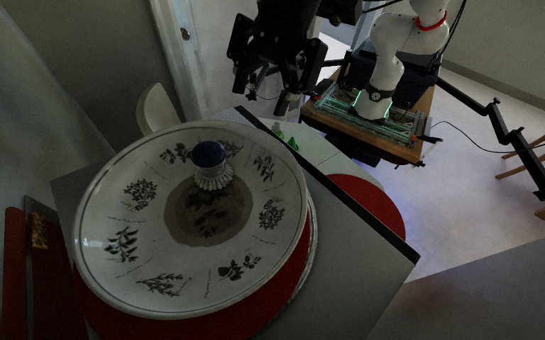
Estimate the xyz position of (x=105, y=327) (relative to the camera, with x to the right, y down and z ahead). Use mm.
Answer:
(-211, 199, 259)

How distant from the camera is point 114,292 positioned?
0.761 ft

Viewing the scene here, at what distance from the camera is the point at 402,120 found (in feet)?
3.500

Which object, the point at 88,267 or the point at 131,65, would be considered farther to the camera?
the point at 131,65

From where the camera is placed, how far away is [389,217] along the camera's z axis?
734 millimetres

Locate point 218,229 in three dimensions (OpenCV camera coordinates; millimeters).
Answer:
(-88, 99, 338)

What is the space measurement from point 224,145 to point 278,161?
0.124 metres

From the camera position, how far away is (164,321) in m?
0.268

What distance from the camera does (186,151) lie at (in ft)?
1.363

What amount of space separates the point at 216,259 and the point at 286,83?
0.888 ft

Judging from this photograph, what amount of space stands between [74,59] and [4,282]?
3.511 ft

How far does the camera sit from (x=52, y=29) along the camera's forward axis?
2.723ft

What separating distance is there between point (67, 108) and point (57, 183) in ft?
2.364

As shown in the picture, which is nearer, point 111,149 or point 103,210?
point 103,210

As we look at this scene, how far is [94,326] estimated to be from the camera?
0.258 meters

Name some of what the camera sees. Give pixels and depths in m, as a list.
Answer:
- grey board (54, 219): 0.412 m
- large white bowl (183, 263): 0.300 m
- round placemat (312, 212): 0.384 m

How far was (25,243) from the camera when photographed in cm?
32.2

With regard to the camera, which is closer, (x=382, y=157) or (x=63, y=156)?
(x=63, y=156)
